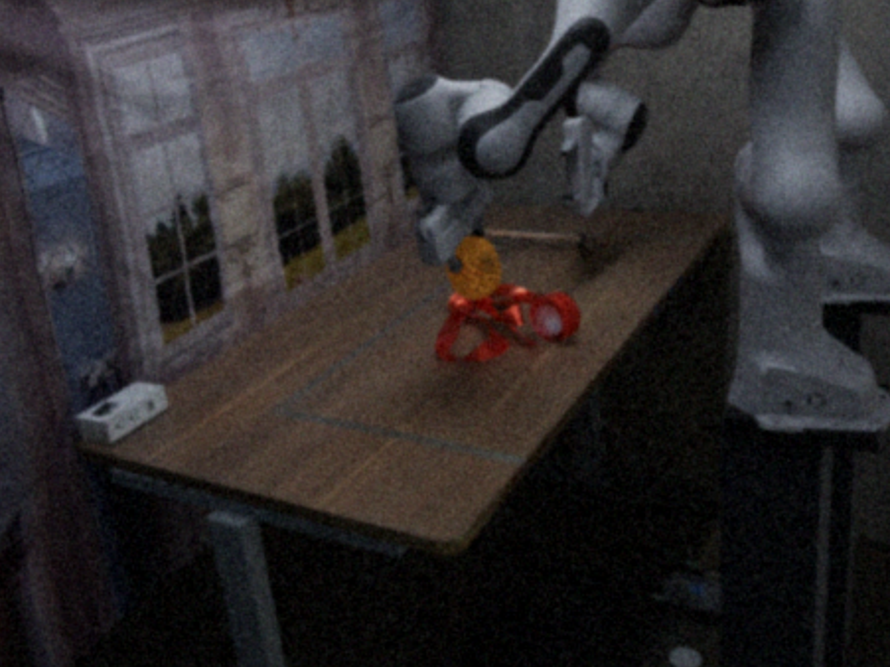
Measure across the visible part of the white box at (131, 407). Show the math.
Real size ≈ 15.6 cm
Edge pixels: (82, 437), (164, 388)
Size in the image = √((164 − 82)² + (437 − 388)²) = 96 px
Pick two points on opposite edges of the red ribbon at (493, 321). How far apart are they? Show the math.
Real size ≈ 28.2 cm
Edge pixels: (438, 334), (576, 303)
Size in the image = √((576 − 438)² + (334 − 303)²) = 141 px
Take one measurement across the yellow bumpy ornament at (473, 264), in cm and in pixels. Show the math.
Real size ≈ 10.0 cm
Edge pixels: (473, 236), (473, 299)
Size in the image = 299 − 236 = 63 px
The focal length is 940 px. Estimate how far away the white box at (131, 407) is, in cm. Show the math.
Depth = focal length × real size / size in the image = 940 × 15.6 / 96 = 152.8 cm
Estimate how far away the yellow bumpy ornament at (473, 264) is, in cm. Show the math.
Depth = focal length × real size / size in the image = 940 × 10.0 / 63 = 149.2 cm
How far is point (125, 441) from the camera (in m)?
1.561
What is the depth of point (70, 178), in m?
1.489
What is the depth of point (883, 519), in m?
2.409
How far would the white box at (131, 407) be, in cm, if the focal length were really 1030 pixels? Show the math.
Depth = focal length × real size / size in the image = 1030 × 15.6 / 96 = 167.4 cm
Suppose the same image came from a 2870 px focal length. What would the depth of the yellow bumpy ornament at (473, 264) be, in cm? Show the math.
Depth = focal length × real size / size in the image = 2870 × 10.0 / 63 = 455.6 cm
